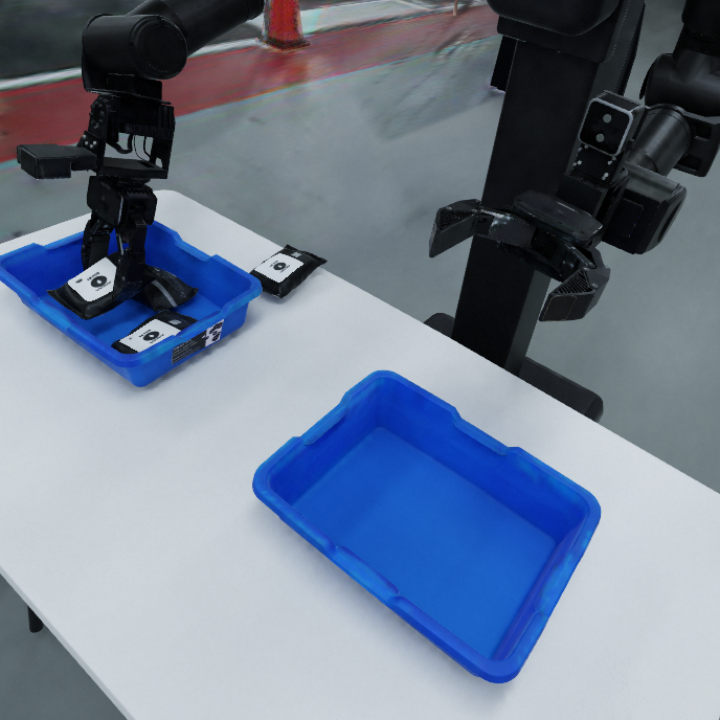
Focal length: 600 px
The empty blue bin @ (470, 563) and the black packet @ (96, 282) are 0.634 m apart.
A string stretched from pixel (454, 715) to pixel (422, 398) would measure 0.333 m.
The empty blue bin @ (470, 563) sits 0.670 m from the camera.
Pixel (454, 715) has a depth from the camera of 0.564 m.
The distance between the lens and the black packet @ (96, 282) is 0.881 m.
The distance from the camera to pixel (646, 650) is 0.613 m.
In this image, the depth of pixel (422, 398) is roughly 0.750 m.
